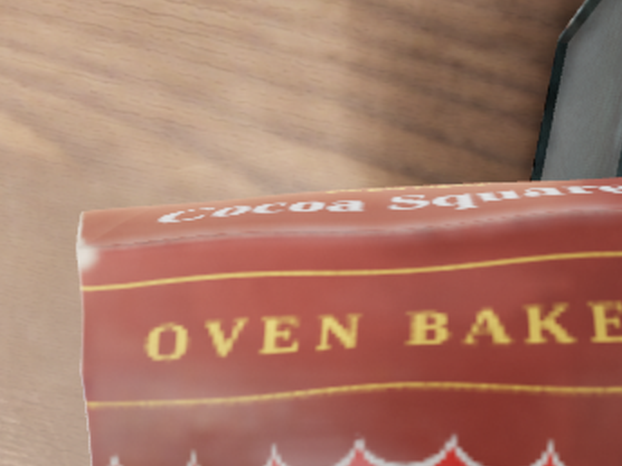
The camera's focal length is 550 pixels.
The camera sees the spot at pixel (78, 123) at a depth of 211 mm.
The camera sees the spot at pixel (282, 403) at a depth of 44 mm.
The camera sees the spot at pixel (297, 156) at a depth of 196 mm.
The camera sees the spot at pixel (270, 147) at a depth of 198 mm.
The camera sees the spot at pixel (2, 18) at a depth of 216 mm.
The camera sees the spot at pixel (255, 129) at a depth of 199 mm.
The spot at pixel (277, 114) lies at roughly 197 mm from the camera.
The distance of the spot at pixel (282, 403) from the spot at pixel (78, 123) is about 192 mm.
